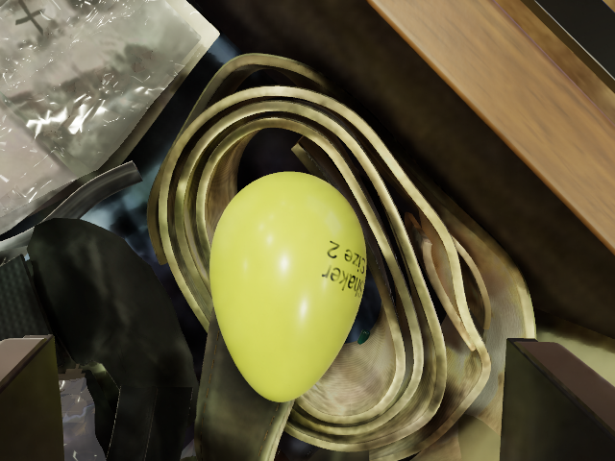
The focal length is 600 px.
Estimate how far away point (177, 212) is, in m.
0.15
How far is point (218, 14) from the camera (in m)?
0.24
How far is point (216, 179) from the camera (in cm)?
16.9
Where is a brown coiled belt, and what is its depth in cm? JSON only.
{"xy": [453, 372], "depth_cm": 18.4}
